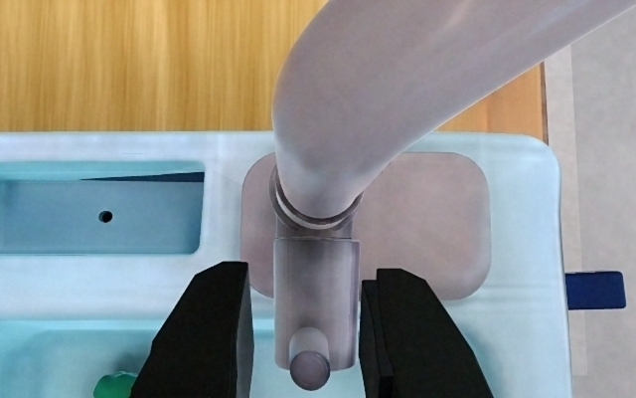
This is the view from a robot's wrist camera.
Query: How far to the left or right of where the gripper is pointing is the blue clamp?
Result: right by 11.8 cm
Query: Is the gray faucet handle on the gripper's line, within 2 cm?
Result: yes
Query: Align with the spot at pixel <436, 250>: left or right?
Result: right
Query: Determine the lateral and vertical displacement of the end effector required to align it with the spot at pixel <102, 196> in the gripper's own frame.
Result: left by 9.2 cm and down by 2.8 cm
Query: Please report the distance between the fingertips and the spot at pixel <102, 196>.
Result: 14.7 cm
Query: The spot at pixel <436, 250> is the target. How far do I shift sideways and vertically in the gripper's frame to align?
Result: right by 4.2 cm and down by 2.3 cm
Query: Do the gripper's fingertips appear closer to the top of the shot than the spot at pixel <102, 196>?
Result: no
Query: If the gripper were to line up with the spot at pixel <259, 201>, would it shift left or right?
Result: left
